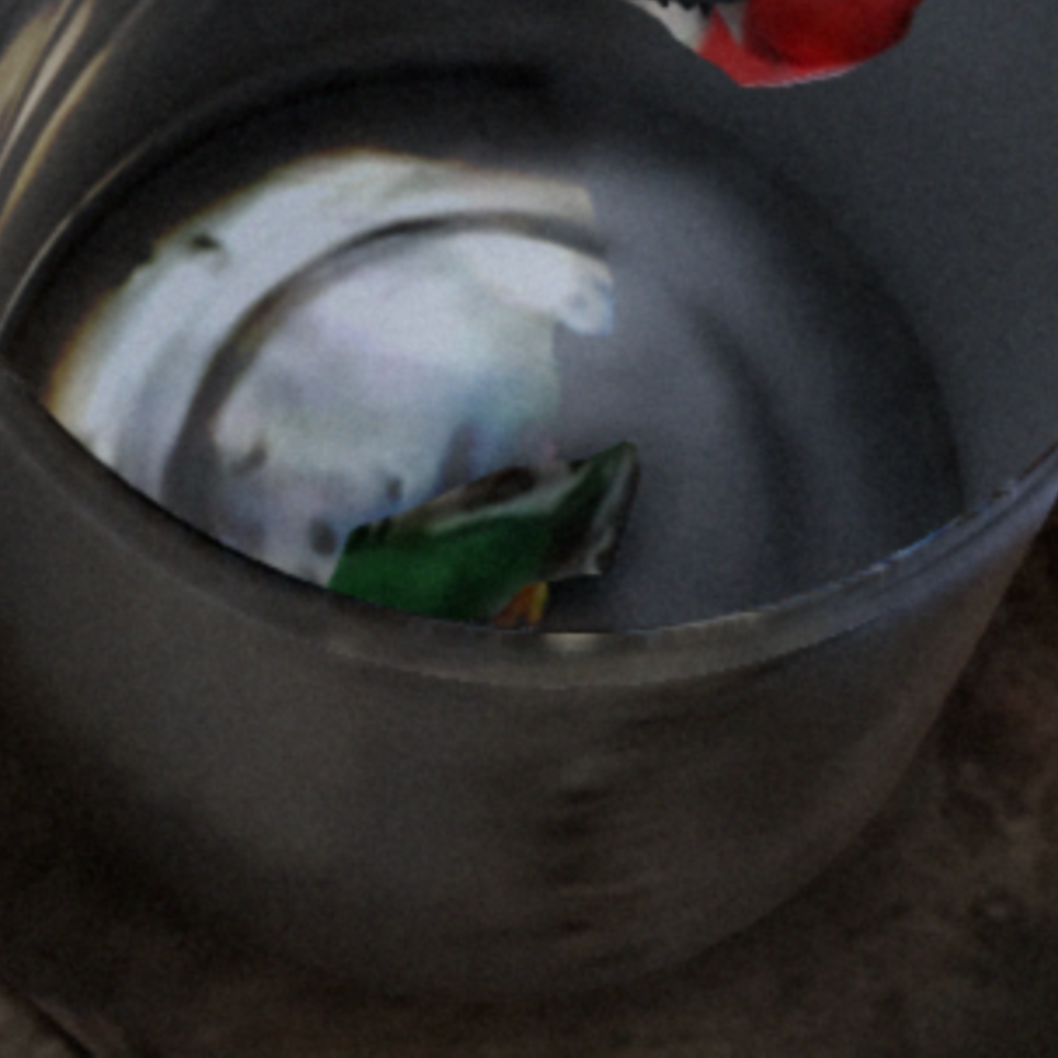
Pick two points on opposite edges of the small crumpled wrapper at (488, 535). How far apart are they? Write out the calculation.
True span ≈ 2.0 cm
Opposite edges: (468, 484), (514, 598)
Apparent span = √((514 - 468)² + (598 - 484)²) = 123 px
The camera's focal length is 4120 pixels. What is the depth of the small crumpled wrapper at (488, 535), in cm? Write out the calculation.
Depth = focal length · true span / apparent span = 4120 · 2.0 / 123 = 67.0 cm
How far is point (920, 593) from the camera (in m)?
0.511
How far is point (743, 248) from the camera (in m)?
0.705
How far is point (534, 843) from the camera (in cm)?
56.4
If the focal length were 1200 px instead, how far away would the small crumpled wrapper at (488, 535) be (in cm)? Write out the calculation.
Depth = focal length · true span / apparent span = 1200 · 2.0 / 123 = 19.5 cm
